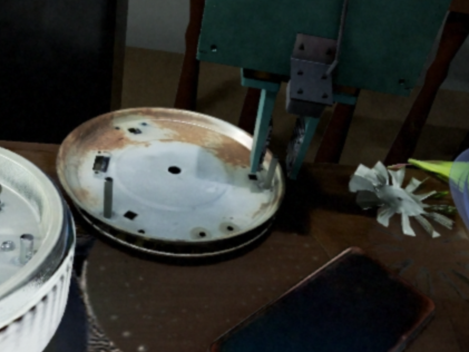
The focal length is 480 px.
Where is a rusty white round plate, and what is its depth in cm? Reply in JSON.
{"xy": [132, 179], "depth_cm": 37.6}
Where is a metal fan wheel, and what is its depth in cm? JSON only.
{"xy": [389, 202], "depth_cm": 43.5}
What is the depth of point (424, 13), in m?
0.298
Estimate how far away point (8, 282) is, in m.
0.184
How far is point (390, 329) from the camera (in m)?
0.302
